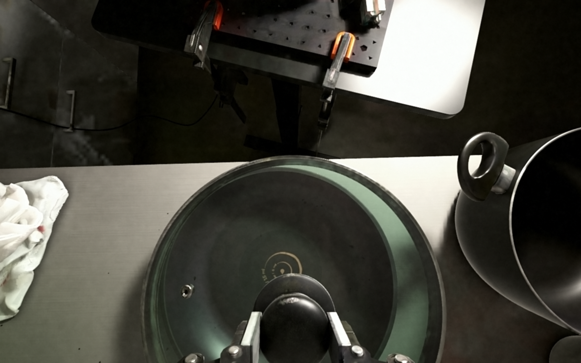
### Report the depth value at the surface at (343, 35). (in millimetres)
314mm

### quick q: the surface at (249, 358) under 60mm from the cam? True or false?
false

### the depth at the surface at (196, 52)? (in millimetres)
295mm

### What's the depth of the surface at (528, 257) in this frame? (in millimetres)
335mm

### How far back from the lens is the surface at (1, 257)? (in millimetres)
315mm

